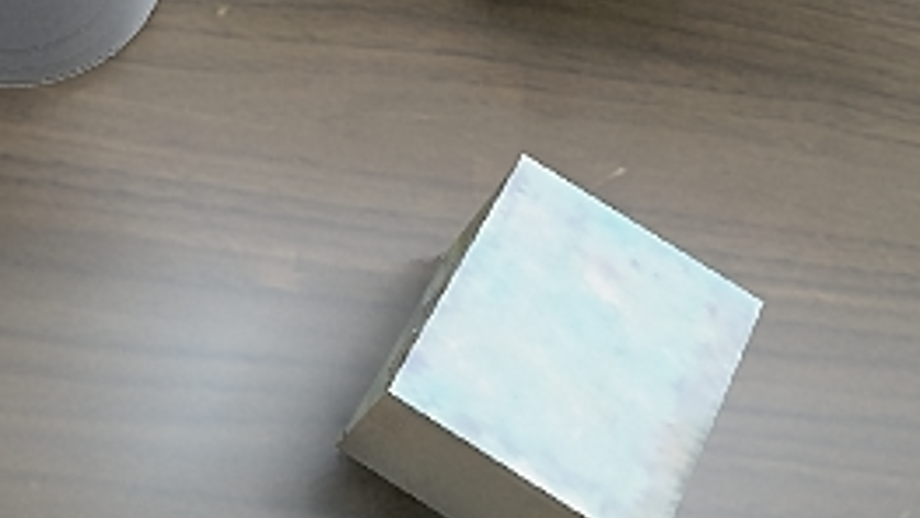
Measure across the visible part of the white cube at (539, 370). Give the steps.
Physical size ≈ 6.2 cm
Edge pixels: (422, 297), (693, 465)
Size in pixels = √((693 − 422)² + (465 − 297)²) = 319 px
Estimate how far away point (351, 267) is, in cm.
27.3
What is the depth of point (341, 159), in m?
0.28
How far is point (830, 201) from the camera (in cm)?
30.5
